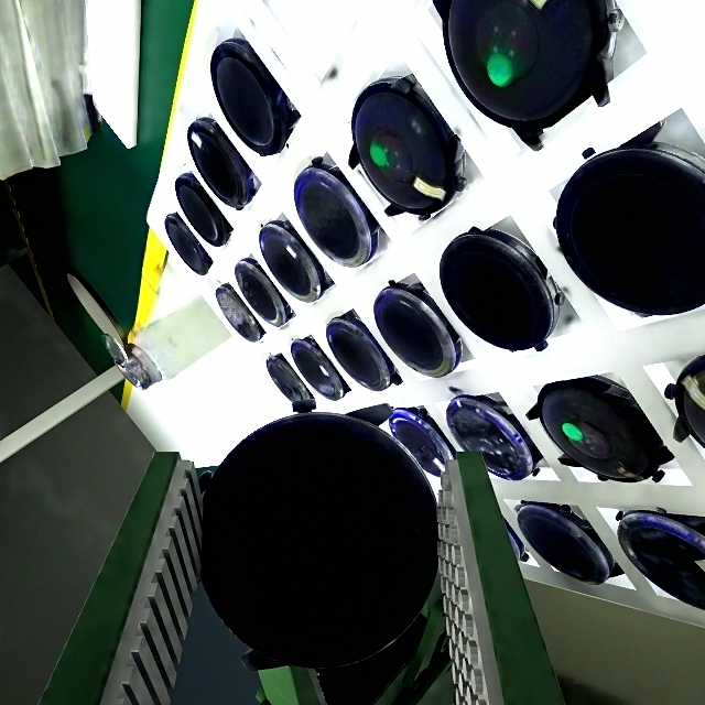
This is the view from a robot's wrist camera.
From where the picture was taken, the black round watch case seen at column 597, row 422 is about 217 mm away.
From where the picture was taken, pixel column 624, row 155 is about 150 mm away.
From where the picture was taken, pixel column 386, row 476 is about 119 mm away.
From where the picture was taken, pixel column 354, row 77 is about 208 mm away.
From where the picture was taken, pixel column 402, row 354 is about 294 mm away.
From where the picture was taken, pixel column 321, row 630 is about 115 mm away.
